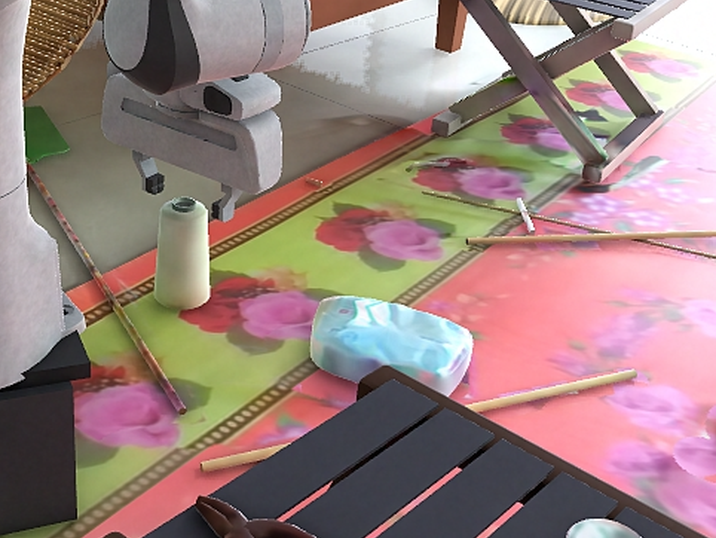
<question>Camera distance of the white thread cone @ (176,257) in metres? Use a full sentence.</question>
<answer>The white thread cone @ (176,257) lies at roughly 1.17 meters from the camera.</answer>
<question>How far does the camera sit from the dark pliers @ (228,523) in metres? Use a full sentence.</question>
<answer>From where the picture was taken, the dark pliers @ (228,523) is about 0.56 meters away.</answer>
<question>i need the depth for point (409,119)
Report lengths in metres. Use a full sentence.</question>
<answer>Along the camera's viewing axis, point (409,119) is 1.72 meters out.</answer>
